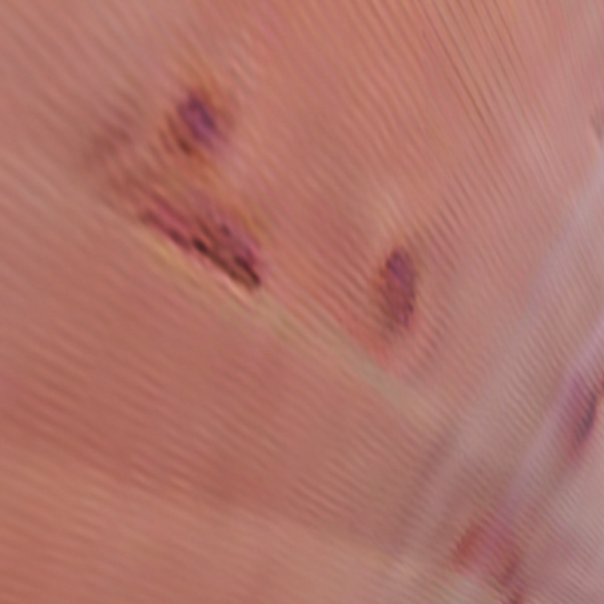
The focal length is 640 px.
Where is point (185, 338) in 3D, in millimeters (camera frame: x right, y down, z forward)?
(-21, 7, 123)

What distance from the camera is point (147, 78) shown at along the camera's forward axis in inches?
4.53

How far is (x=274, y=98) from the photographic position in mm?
132

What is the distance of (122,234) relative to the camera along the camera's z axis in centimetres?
11.4

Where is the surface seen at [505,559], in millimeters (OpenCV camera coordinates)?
(74, 93, 216)

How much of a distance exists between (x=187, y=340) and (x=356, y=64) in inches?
2.83

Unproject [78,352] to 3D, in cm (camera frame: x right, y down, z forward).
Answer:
(-3.5, 0.9, 11.1)

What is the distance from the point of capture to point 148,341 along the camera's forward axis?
119mm

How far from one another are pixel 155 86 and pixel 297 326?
0.177ft

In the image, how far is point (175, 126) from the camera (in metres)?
0.119

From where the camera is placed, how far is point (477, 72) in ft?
0.581

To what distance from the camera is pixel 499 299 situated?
19.6 cm

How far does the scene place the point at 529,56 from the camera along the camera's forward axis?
0.194 m

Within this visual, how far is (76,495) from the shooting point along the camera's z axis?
0.112m
